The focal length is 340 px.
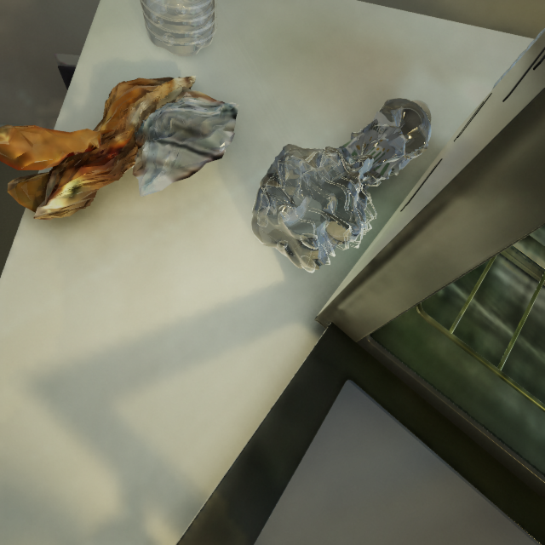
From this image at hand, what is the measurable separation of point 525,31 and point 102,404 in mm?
1138

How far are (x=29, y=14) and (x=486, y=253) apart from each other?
42.43 inches

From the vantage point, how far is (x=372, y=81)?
1.092 feet

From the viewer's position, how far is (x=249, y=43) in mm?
324

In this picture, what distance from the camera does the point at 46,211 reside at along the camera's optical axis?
0.209 meters

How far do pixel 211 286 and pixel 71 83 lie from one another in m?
0.207

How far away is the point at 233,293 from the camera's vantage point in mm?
233

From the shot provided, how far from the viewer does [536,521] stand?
18.3 centimetres

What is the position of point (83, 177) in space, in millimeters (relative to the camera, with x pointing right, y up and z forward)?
(-115, 58, 205)

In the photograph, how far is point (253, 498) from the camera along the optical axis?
5.64 inches

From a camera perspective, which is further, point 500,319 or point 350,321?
point 500,319

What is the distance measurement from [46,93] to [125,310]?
107.4cm

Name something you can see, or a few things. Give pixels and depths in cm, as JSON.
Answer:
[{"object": "crumpled plastic bottle", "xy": [293, 203], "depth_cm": 20.8}, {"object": "crumpled snack bag", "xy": [187, 131], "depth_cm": 21.6}]

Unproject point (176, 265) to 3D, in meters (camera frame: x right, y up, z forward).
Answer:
(-0.066, 0.005, 0.234)

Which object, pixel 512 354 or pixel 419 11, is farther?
pixel 419 11

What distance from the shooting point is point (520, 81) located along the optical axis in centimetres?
13.3

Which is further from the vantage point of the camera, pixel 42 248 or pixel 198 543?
pixel 42 248

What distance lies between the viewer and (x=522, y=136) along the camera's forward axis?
3.44 inches
